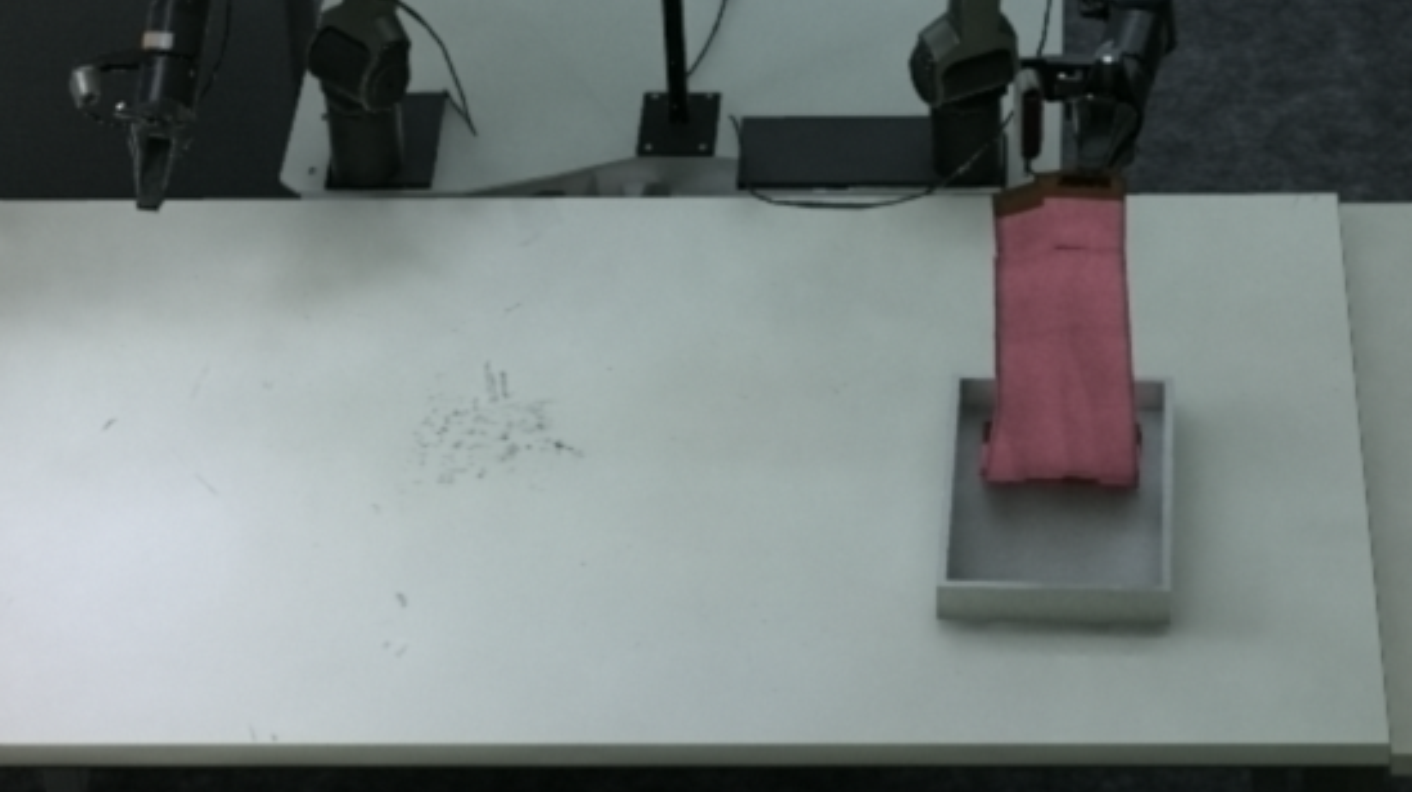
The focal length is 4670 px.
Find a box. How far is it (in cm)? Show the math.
Position in the image: (1073, 531)
Opposite edges: (941, 497), (1172, 500)
Apparent span = √((1172 - 941)² + (500 - 497)²) = 231 px
Real span ≈ 20.6 cm
Distance from the camera = focal length × real span / apparent span = 4670 × 20.6 / 231 = 416.5 cm
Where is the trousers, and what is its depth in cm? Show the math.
Position in the image: (1058, 433)
Opposite edges: (995, 322), (1131, 328)
Apparent span = √((1131 - 995)² + (328 - 322)²) = 136 px
Real span ≈ 11.9 cm
Distance from the camera = focal length × real span / apparent span = 4670 × 11.9 / 136 = 408.6 cm
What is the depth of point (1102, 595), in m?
4.075
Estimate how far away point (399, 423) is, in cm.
435.3
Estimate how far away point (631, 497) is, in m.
4.254
